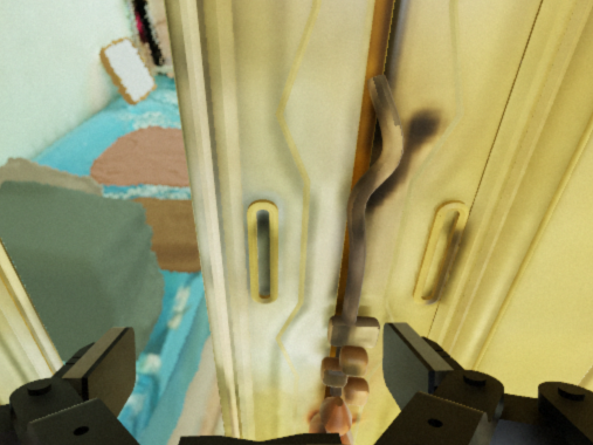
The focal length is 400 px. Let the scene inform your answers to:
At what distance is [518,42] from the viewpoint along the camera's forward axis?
187 millimetres

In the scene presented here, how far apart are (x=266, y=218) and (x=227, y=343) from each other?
123 millimetres

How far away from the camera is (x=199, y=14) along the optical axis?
0.171 m

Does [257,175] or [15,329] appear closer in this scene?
[257,175]

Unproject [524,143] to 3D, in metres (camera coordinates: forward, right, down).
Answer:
(0.218, 0.118, -0.042)

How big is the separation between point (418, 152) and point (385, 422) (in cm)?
28.0

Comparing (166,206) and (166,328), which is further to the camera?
(166,328)

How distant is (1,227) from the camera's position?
0.233m

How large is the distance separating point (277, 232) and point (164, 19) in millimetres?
128

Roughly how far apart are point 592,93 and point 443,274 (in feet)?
0.409

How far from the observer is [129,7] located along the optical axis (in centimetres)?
15.7

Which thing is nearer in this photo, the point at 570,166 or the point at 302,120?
the point at 302,120

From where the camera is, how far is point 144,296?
0.264 metres

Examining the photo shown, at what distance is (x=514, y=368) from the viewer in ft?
1.094

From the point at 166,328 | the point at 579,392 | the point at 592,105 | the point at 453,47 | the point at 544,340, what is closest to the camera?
the point at 579,392

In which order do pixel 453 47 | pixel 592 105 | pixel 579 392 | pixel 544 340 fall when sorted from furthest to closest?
pixel 544 340
pixel 592 105
pixel 453 47
pixel 579 392

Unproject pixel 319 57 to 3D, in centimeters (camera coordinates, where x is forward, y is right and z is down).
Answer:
(18.6, 1.0, -7.7)

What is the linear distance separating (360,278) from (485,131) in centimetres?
10.5

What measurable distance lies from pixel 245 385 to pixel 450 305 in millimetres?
176

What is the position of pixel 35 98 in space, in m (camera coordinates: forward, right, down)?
(0.183, -0.126, -0.060)

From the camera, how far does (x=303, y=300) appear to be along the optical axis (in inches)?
11.24

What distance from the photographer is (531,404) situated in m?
0.100

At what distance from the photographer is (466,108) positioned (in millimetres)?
205
